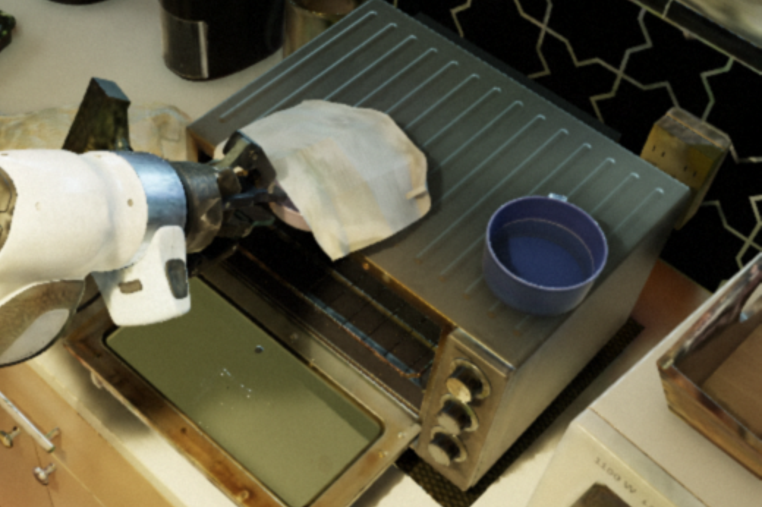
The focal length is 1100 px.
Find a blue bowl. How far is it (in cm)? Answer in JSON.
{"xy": [526, 249], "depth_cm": 100.9}
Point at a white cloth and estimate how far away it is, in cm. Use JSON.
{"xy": [334, 185], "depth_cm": 98.9}
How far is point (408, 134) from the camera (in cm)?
111.9
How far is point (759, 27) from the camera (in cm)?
112.1
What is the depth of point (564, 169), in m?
1.10
